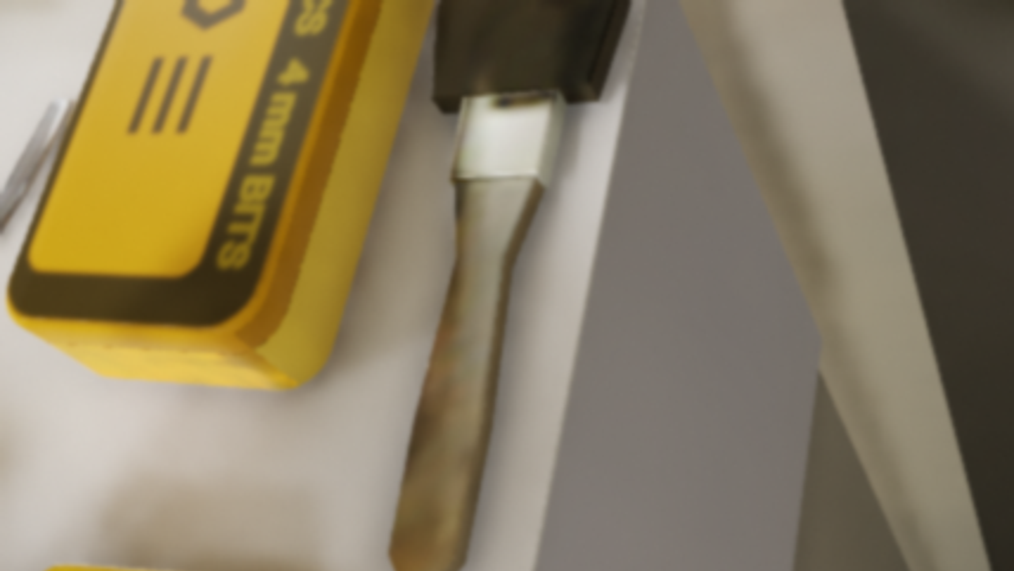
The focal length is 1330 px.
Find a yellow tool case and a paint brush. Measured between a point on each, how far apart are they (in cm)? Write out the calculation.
Yellow tool case: pixel (223, 143), depth ≈ 34.4 cm
Paint brush: pixel (510, 150), depth ≈ 34.6 cm
Difference in the image plane ≈ 7.4 cm
Depth difference = 34.6 - 34.4 = 0.2 cm
Distance = √(difference in the image plane² + depth difference²) = √(7.4² + 0.2²) = 7.4 cm
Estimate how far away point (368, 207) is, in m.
0.361
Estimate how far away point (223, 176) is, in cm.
34.0
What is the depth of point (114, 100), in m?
0.364
